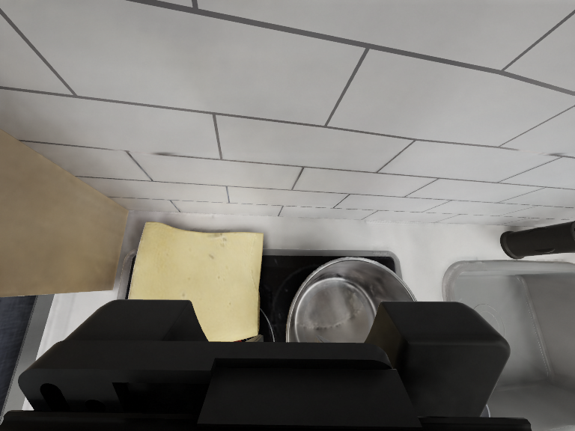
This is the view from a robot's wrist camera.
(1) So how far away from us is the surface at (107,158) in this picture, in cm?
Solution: 12.5
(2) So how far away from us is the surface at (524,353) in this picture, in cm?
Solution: 32.2
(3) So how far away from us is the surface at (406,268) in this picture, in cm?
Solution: 25.4
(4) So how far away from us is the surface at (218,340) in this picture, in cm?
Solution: 18.7
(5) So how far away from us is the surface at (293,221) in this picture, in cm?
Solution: 24.4
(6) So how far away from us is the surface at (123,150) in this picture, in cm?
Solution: 11.8
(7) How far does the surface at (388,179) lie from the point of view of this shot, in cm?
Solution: 15.7
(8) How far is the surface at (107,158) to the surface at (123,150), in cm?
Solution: 1.7
